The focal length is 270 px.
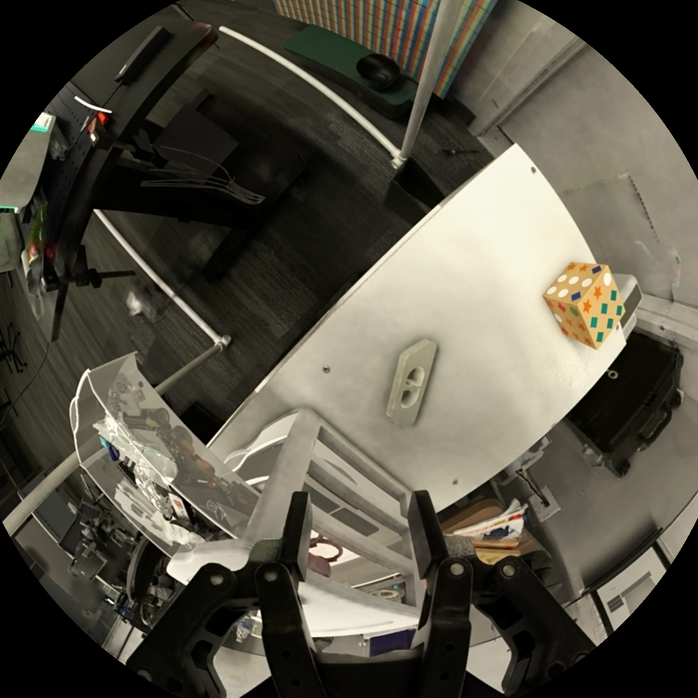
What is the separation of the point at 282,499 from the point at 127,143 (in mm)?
457

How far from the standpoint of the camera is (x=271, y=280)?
1.017m

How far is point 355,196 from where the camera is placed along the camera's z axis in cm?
89.5

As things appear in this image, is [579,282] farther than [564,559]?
No

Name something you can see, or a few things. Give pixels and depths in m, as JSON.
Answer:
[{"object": "black bowl", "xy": [384, 70], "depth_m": 0.554}, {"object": "paper slip", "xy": [173, 529], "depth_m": 0.170}]

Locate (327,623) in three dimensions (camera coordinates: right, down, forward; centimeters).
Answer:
(-2.1, 26.2, 15.9)

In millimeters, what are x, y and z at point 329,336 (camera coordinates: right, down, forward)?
(-18, -12, 251)

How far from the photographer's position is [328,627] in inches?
6.57

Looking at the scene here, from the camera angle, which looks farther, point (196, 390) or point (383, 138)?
point (196, 390)

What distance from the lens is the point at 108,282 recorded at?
1.061 meters

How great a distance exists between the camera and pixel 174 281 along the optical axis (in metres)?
1.042

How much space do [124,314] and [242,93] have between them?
4.226 ft

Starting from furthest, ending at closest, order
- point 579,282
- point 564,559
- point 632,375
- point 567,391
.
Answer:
point 632,375 > point 564,559 > point 567,391 > point 579,282

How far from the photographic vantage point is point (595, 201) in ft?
1.922

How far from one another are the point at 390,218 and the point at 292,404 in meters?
0.869

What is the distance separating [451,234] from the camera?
21.4 cm

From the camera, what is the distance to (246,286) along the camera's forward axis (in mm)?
1031

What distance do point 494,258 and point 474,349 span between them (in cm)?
9.2
